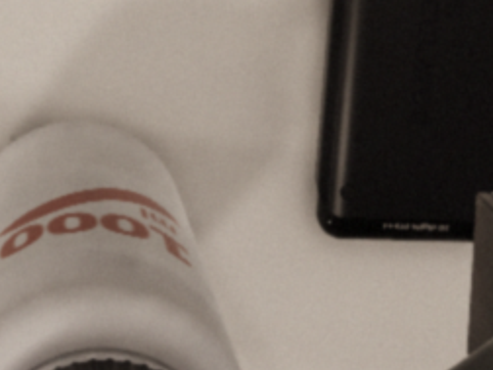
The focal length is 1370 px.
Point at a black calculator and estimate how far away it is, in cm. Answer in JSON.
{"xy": [447, 235], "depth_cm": 57.7}
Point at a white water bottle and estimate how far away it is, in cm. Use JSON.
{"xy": [137, 294], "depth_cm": 38.3}
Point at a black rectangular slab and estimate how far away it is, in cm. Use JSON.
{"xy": [429, 138], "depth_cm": 56.0}
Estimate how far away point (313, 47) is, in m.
0.570
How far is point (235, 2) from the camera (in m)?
0.564
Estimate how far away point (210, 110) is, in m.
0.574
